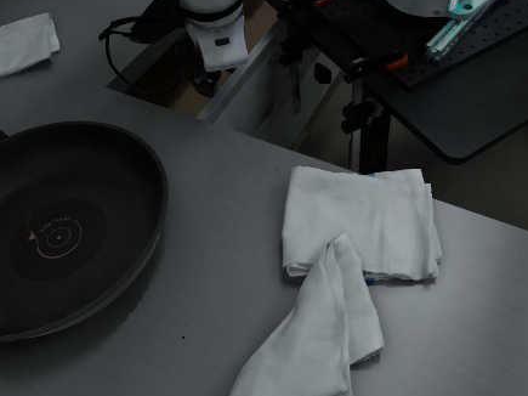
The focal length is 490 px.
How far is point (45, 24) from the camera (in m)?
0.909
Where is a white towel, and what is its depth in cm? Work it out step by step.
Pixel: (395, 213)
Edges: (283, 224), (434, 224)
Size in the image = 434 - 283 = 151 px
Actual size ~ 18.7 cm
Distance from the camera = focal length * actual size / size in the image = 490 * 18.7 / 151 = 60.7 cm
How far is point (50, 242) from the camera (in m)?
0.635
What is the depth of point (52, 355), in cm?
55.0
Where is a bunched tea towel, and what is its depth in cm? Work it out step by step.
Pixel: (300, 375)
Edges: (271, 332), (350, 385)
Size in the image = sqrt((350 - 271)**2 + (385 - 332)**2) = 95 px
Actual size ~ 9.8 cm
Distance from the camera = focal length * actual size / size in the image = 490 * 9.8 / 95 = 50.5 cm
